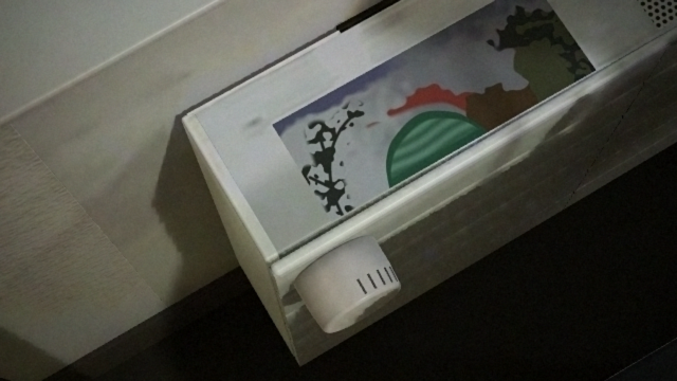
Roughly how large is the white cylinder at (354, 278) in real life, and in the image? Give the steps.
Real size ≈ 6.1 cm
Edges: (308, 307), (388, 259)
Size in the image = √((388 - 308)² + (307 - 259)²) = 93 px
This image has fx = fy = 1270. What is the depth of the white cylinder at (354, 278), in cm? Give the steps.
Distance = focal length · real size / size in the image = 1270 · 6.1 / 93 = 83.3 cm
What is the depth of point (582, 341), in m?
1.409
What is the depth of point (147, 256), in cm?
111.1
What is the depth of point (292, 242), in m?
0.806
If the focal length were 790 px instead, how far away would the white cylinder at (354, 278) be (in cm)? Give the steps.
Distance = focal length · real size / size in the image = 790 · 6.1 / 93 = 51.8 cm
